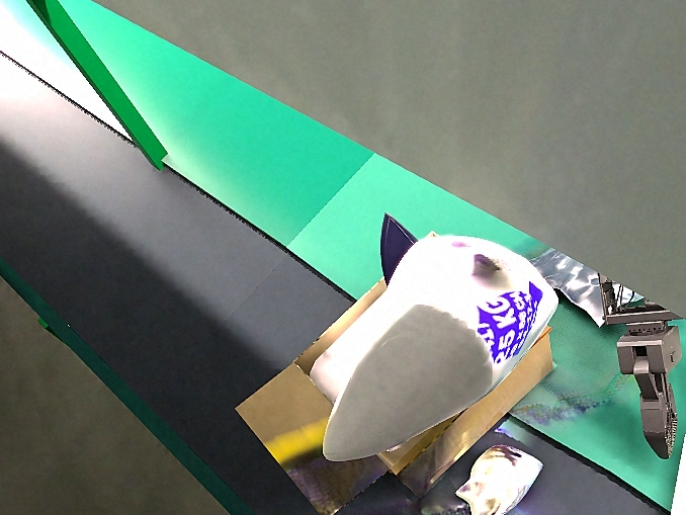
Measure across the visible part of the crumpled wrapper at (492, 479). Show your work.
Real span ≈ 8.4 cm
Endpoints: (472, 466), (520, 498)
Span in pixels = √((520 − 472)² + (498 − 466)²) = 58 px
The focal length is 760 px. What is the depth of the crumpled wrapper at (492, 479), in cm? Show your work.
Distance from the camera = focal length × real span / span in pixels = 760 × 8.4 / 58 = 110.1 cm
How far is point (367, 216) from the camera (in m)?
1.414
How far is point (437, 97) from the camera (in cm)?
65.7
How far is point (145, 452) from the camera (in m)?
2.211
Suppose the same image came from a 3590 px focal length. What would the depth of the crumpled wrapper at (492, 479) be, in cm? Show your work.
Distance from the camera = focal length × real span / span in pixels = 3590 × 8.4 / 58 = 519.9 cm
